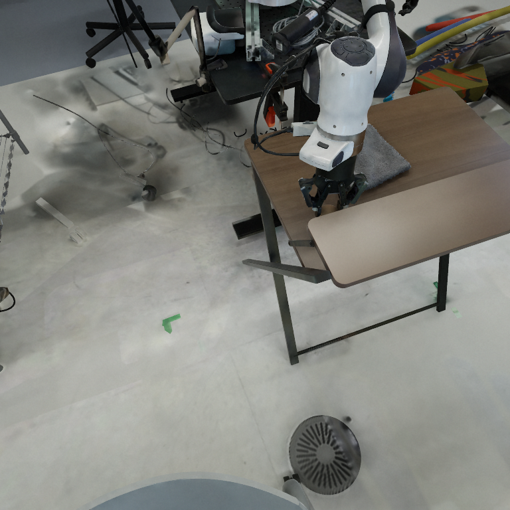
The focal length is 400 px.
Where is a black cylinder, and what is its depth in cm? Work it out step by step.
Location: (289, 35)
Opposite edges: (275, 47), (317, 8)
Apparent size = √((317 − 275)² + (47 − 8)²) = 57 px
Actual size ≈ 16.6 cm
Depth = focal length × actual size / apparent size = 400 × 16.6 / 57 = 116.5 cm
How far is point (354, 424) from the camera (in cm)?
133.1
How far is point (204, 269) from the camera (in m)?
1.68
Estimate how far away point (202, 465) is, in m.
1.29
